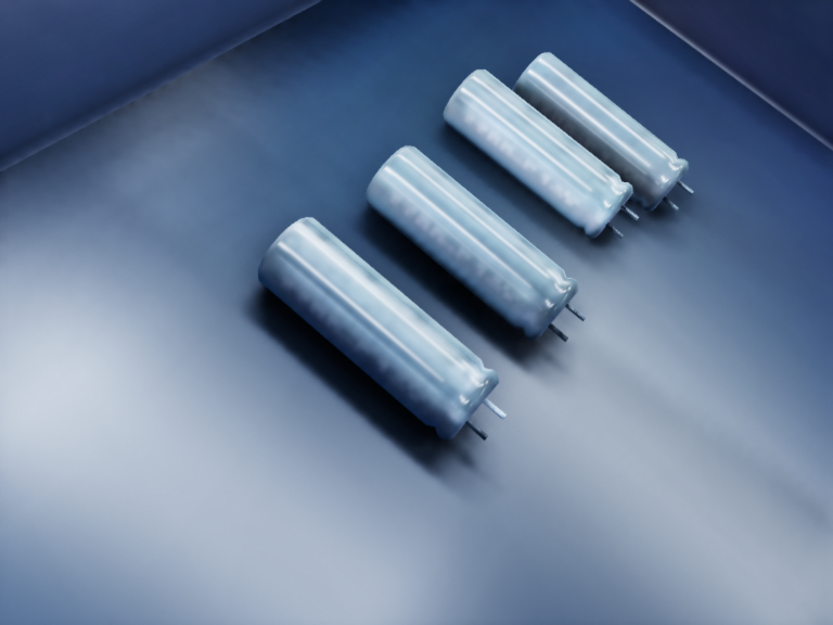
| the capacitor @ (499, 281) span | 1.6 inches |
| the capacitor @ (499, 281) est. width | 0.5 inches |
